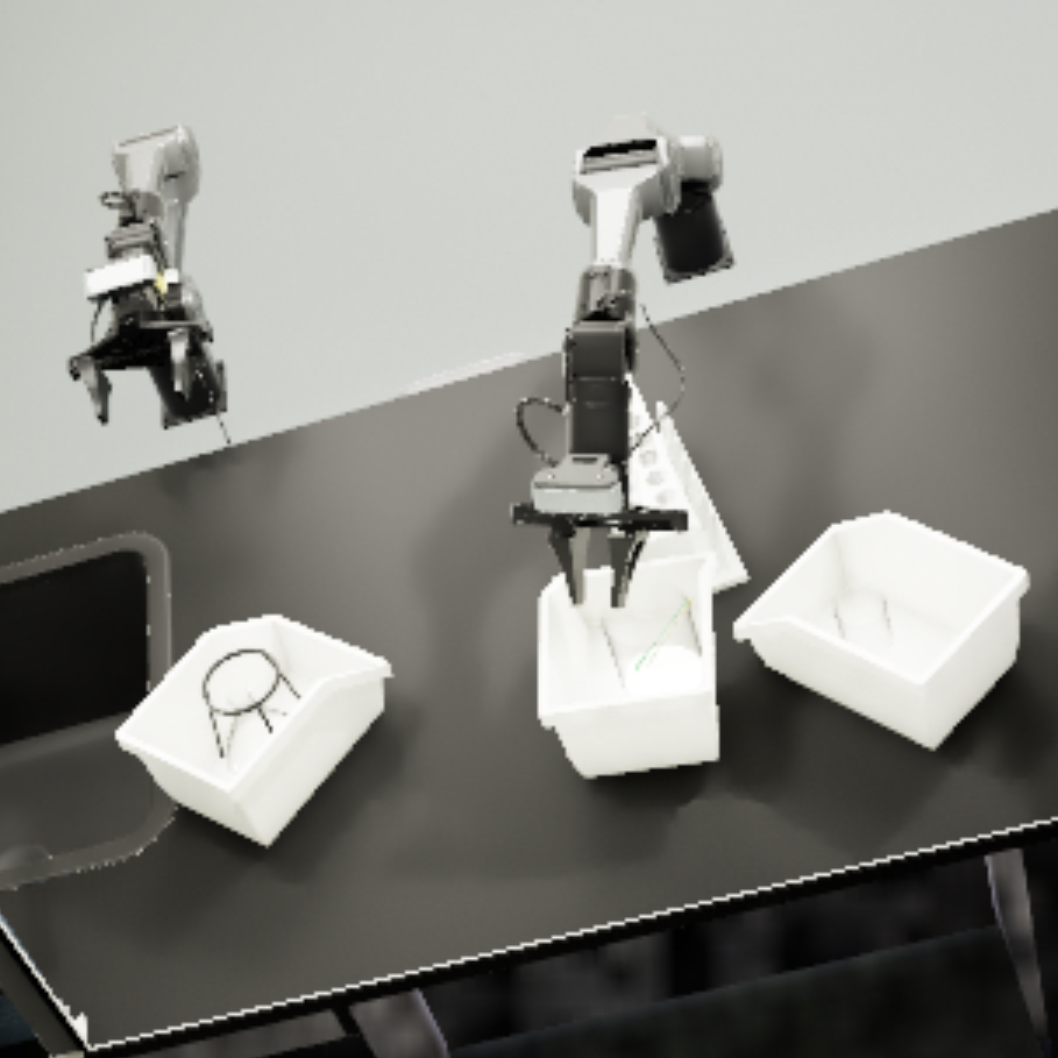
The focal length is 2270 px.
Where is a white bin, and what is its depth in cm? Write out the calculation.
Pixel: (930, 696)
Edge pixels: (791, 565), (1005, 672)
Span in the image = √((1005 - 791)² + (672 - 565)²) = 239 px
Real span ≈ 22.1 cm
Depth = focal length · real span / span in the image = 2270 · 22.1 / 239 = 209.9 cm
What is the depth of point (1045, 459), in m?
2.199
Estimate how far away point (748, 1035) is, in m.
2.710
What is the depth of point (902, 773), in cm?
201.3
